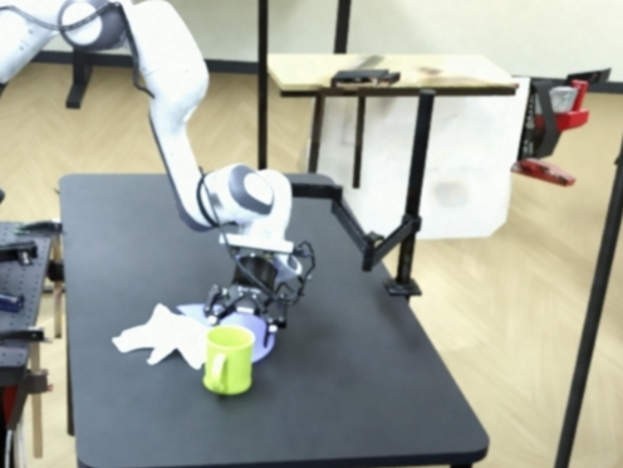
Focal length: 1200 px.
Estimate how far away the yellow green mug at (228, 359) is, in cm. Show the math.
Actual size ≈ 12.6 cm
Endpoints: (227, 394), (229, 325)
Size in pixels = √((229 - 227)² + (394 - 325)²) = 69 px
Distance from the camera = focal length · actual size / size in pixels = 1200 · 12.6 / 69 = 219.1 cm
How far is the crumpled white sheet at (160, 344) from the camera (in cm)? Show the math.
Actual size ≈ 10.2 cm
Endpoints: (152, 363), (174, 314)
Size in pixels = √((174 - 152)² + (363 - 314)²) = 54 px
Distance from the camera = focal length · actual size / size in pixels = 1200 · 10.2 / 54 = 226.7 cm
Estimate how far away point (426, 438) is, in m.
2.042
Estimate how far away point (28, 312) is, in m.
2.309
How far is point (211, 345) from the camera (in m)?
2.084
